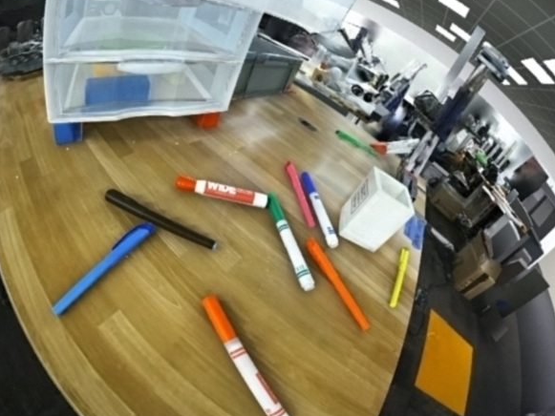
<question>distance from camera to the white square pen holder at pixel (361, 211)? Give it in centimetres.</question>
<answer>31.8 cm</answer>
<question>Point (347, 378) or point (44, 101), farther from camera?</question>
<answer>Point (44, 101)</answer>
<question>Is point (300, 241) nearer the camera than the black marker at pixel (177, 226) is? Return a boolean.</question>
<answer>False</answer>
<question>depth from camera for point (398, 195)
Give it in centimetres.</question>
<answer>34.9 cm</answer>
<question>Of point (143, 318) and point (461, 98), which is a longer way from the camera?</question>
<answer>Point (461, 98)</answer>
